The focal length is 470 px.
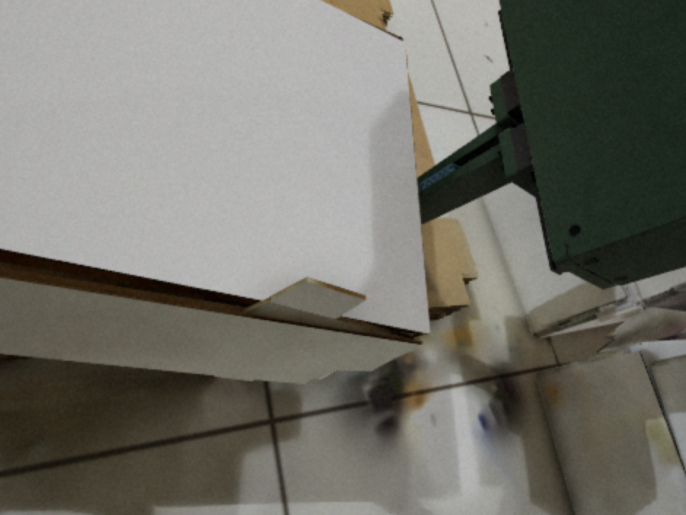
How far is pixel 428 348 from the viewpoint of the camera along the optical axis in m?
0.397

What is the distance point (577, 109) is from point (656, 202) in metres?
0.054

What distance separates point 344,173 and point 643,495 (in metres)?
0.344

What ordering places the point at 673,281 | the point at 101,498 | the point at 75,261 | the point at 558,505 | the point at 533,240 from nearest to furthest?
the point at 75,261
the point at 101,498
the point at 673,281
the point at 558,505
the point at 533,240

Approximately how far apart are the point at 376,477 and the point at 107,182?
26.9 centimetres

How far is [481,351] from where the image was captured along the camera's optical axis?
1.391ft

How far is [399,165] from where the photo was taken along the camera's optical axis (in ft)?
0.784

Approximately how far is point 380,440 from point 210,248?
0.233 m

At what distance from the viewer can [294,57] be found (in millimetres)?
235

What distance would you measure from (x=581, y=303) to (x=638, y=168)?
28.5 centimetres

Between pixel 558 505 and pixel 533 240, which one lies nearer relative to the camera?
pixel 558 505

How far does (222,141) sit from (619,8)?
165 mm

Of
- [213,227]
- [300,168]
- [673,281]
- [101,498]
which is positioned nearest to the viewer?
[213,227]

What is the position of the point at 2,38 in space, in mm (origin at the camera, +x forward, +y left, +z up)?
(168, 119, 76)

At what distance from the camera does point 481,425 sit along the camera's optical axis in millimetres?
390

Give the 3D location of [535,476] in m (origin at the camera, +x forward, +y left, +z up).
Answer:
(0.395, -0.166, -0.189)

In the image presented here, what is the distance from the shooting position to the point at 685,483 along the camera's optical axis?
32.6cm

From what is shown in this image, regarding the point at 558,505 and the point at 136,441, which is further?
the point at 558,505

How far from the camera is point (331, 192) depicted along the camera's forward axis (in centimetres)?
21.0

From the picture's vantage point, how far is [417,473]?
13.57 inches

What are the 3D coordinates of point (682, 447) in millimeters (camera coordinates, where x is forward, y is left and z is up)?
(327, -242, -136)

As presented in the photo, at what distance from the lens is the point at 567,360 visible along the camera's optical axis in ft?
1.555

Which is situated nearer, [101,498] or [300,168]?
[300,168]
